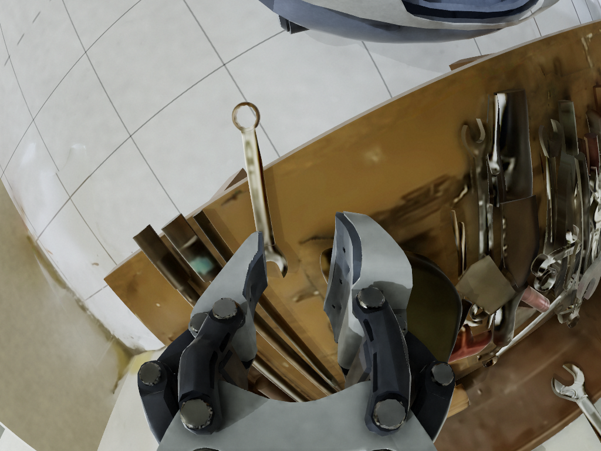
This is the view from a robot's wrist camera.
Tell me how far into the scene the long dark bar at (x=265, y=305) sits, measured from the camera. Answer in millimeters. 218
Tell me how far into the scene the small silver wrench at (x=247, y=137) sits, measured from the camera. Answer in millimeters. 170
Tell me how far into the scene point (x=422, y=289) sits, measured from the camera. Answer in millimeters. 190
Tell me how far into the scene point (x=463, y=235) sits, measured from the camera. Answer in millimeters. 205
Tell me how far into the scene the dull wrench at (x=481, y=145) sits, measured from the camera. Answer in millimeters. 172
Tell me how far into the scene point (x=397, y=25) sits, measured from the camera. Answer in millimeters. 310
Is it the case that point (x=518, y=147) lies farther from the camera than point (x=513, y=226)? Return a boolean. false
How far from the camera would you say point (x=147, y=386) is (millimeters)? 64
